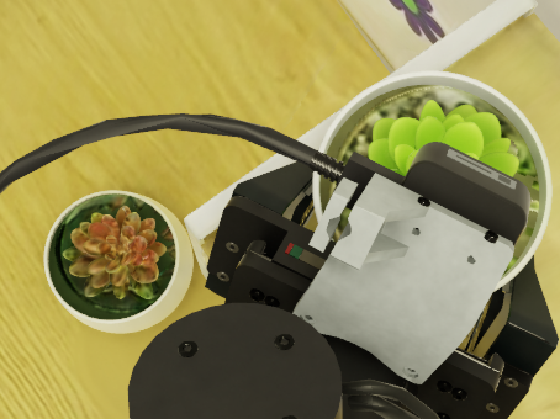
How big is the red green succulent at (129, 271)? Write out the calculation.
Real size ≈ 10.1 cm
Edge pixels: (66, 208), (170, 312)
Size in pixels = sqrt((170 - 66)^2 + (312 - 208)^2) = 147 px
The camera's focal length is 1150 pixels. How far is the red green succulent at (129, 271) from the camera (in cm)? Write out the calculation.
Distance = focal length * real size / size in pixels = 1150 * 10.1 / 147 = 79.0 cm
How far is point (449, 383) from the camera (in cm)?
41.1
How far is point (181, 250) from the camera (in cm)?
78.4
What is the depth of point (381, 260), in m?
0.375
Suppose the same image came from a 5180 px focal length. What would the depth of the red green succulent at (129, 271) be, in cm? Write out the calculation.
Distance = focal length * real size / size in pixels = 5180 * 10.1 / 147 = 355.9 cm
